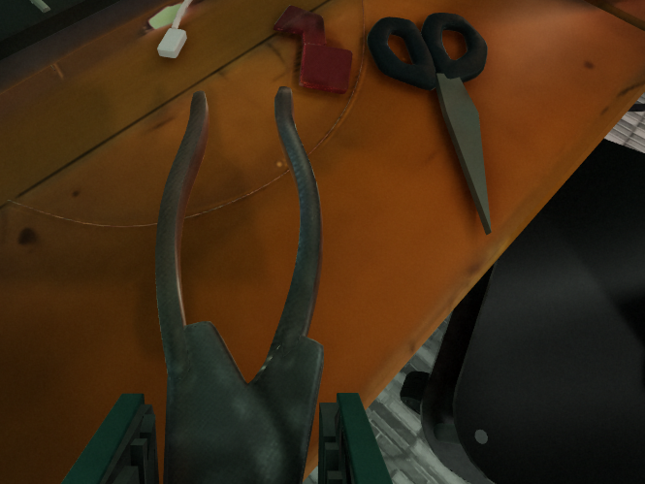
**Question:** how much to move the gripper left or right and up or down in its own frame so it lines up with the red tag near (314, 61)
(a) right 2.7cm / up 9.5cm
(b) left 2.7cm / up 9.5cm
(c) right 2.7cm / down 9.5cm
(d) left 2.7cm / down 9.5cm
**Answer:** a

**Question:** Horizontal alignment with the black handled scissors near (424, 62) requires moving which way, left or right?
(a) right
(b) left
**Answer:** a

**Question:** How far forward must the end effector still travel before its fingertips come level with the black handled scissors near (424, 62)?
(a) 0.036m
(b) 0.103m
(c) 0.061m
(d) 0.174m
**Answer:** d

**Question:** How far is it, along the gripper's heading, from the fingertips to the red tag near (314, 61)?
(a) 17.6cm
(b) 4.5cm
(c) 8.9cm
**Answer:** a

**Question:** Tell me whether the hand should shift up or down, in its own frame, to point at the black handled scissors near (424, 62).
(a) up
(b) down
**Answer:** a

